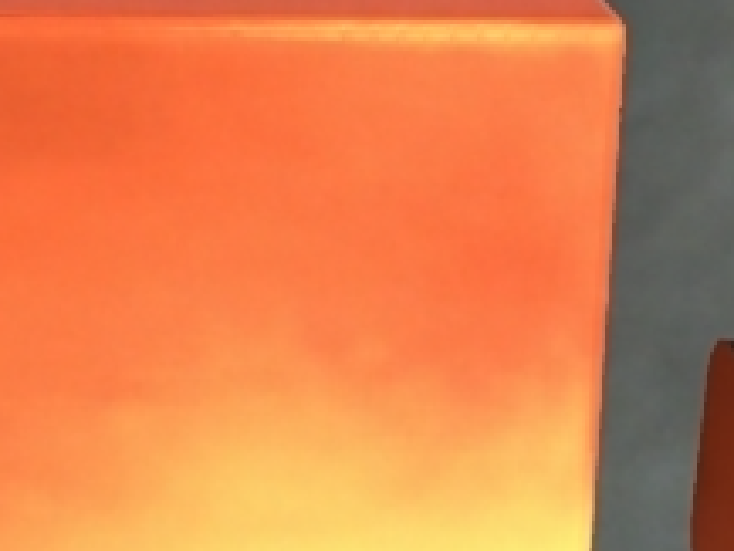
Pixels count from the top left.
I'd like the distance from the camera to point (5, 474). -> approx. 0.154 meters
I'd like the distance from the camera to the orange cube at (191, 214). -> approx. 0.148 meters
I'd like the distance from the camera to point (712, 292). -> approx. 0.229 meters
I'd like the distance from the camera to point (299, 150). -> approx. 0.147 meters
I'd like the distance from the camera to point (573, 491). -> approx. 0.158 meters
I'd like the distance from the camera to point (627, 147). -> approx. 0.222 meters
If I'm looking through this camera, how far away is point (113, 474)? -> approx. 0.155 meters
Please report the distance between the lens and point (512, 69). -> approx. 0.145 meters
